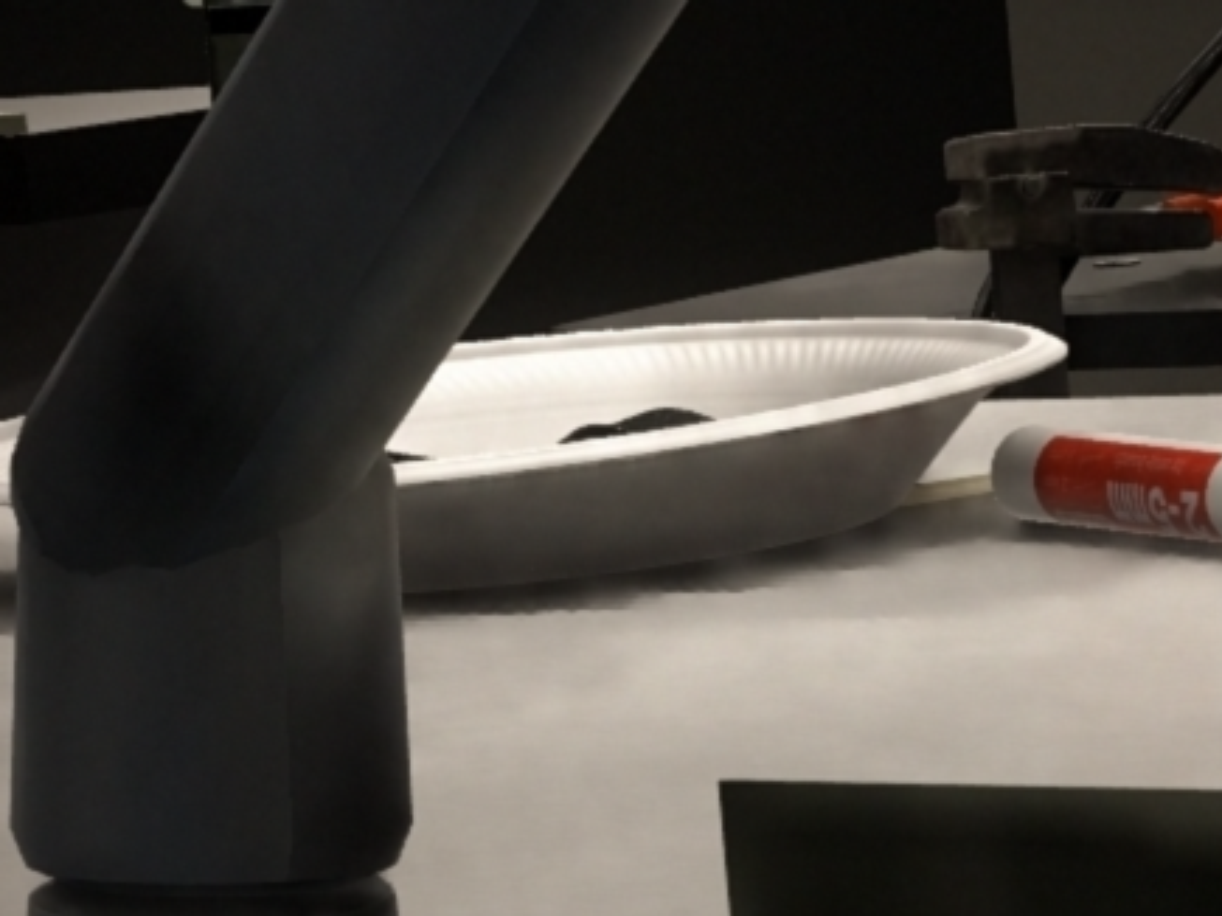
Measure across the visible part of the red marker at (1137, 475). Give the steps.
Physical size ~ 1.7 cm
Opposite edges: (1132, 530), (1142, 435)
Size in the image = sqrt((1142 - 1132)**2 + (530 - 435)**2) = 96 px
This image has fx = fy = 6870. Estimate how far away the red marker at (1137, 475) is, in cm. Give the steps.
Distance = focal length * physical size / size in the image = 6870 * 1.7 / 96 = 121.7 cm
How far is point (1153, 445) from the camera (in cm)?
124.4
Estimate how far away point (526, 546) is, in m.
1.249
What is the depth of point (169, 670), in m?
0.682
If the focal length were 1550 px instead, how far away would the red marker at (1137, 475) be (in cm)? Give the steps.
Distance = focal length * physical size / size in the image = 1550 * 1.7 / 96 = 27.4 cm
